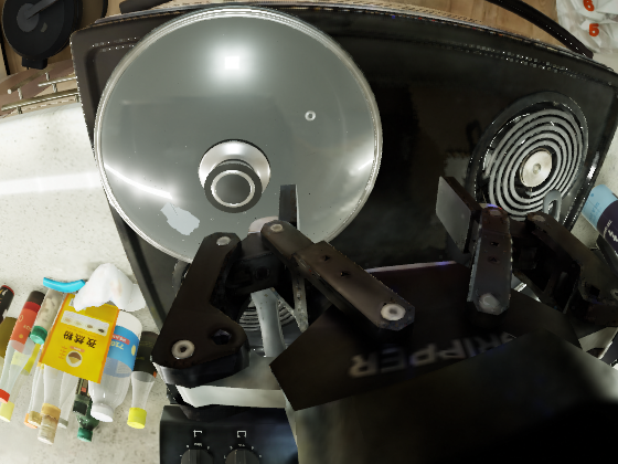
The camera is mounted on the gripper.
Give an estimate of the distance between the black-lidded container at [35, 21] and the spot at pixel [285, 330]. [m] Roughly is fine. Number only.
1.07
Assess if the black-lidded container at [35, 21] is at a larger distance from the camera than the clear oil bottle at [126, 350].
Yes.
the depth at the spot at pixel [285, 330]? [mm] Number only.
602
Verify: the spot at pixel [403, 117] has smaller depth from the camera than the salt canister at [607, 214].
Yes.
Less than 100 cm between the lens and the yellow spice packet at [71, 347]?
Yes.
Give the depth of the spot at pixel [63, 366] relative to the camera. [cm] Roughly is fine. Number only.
46
